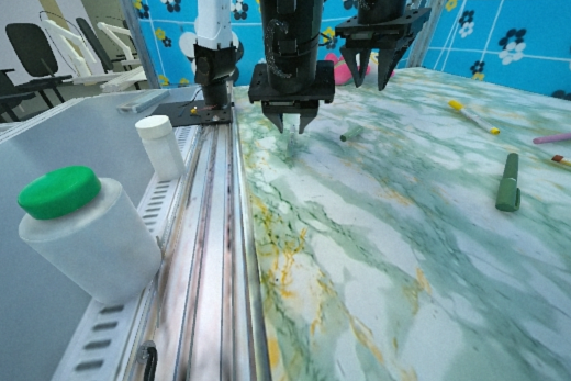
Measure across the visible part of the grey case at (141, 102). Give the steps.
Physical size ~ 17.8 cm
Opposite edges: (119, 114), (169, 89)
Apparent size = sqrt((169 - 119)**2 + (114 - 89)**2) = 56 px
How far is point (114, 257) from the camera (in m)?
0.147
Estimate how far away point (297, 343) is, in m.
0.143
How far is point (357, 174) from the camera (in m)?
0.286
